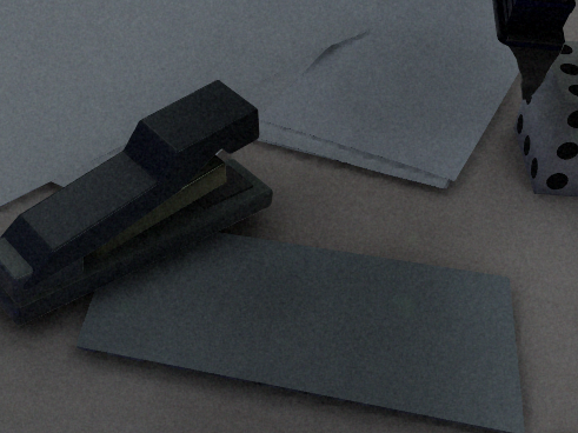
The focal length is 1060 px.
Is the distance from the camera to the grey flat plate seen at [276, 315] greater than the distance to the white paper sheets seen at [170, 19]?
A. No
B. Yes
A. No

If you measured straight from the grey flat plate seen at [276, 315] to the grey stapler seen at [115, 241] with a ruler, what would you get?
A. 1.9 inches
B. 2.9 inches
B. 2.9 inches

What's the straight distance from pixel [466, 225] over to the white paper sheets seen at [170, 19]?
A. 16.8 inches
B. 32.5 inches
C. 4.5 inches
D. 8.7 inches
D. 8.7 inches

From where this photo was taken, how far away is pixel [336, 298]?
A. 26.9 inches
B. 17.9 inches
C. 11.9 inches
B. 17.9 inches

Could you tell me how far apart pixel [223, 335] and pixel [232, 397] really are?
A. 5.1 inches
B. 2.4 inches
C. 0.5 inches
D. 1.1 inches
D. 1.1 inches

